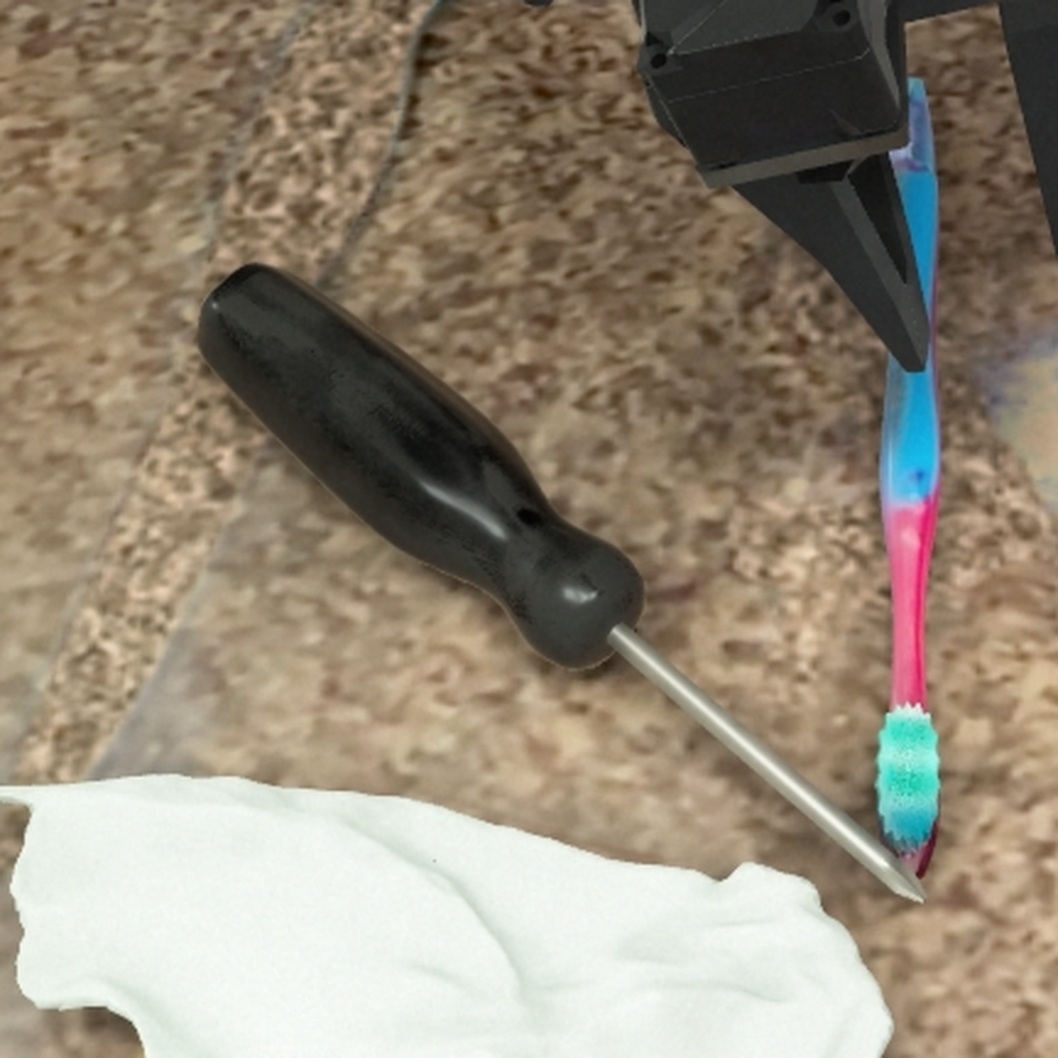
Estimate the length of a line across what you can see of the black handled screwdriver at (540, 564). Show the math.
Physical size ≈ 18.4 cm
Edge pixels: (211, 290), (920, 882)
Apparent size = √((920 − 211)² + (882 − 290)²) = 924 px
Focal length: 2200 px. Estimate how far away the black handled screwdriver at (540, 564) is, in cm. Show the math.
Distance from the camera = focal length × physical size ÷ apparent size = 2200 × 18.4 ÷ 924 = 43.8 cm
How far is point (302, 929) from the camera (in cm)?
37.0
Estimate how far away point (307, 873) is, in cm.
37.8
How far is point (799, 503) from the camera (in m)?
0.44
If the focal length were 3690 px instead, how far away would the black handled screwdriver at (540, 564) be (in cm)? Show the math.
Distance from the camera = focal length × physical size ÷ apparent size = 3690 × 18.4 ÷ 924 = 73.5 cm
